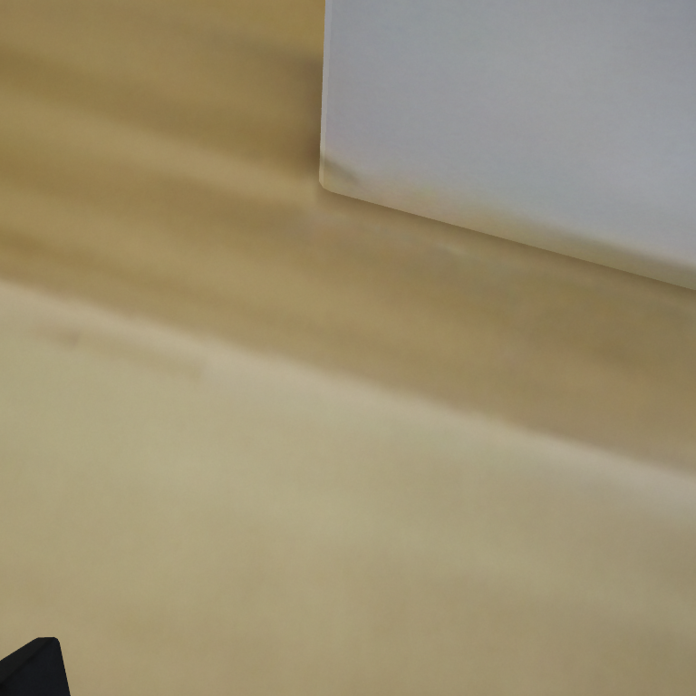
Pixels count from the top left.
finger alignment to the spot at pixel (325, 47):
8 millimetres left, then 81 millimetres up
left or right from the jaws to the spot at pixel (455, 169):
right
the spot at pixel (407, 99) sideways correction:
6 millimetres right
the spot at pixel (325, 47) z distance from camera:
139 millimetres
